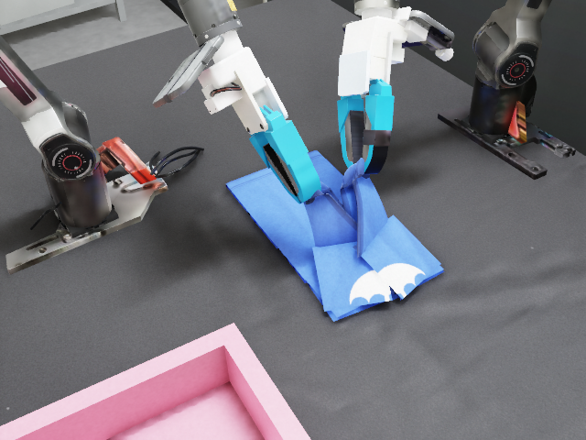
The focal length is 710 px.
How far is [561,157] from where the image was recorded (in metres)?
1.07

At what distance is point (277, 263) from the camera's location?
0.93 meters

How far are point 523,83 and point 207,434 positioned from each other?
65.6 centimetres

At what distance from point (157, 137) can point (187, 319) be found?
0.40m

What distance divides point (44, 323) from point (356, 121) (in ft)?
1.51

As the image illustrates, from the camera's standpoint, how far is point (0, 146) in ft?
3.77

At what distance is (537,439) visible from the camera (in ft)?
2.38

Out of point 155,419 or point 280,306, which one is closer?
point 155,419

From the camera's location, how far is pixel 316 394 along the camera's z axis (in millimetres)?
775

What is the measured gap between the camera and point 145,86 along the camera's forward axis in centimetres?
127.2

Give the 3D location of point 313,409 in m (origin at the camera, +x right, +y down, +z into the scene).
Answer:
(0.022, 0.202, 0.761)

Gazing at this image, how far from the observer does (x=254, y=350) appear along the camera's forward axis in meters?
0.82

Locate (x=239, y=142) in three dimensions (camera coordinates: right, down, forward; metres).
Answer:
(-0.085, -0.123, 1.133)

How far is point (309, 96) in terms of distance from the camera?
1228 millimetres

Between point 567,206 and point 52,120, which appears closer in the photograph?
point 52,120

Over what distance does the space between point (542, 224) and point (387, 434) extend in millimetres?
396

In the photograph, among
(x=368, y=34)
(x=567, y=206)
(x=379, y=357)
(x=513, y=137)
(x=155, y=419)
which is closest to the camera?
(x=155, y=419)
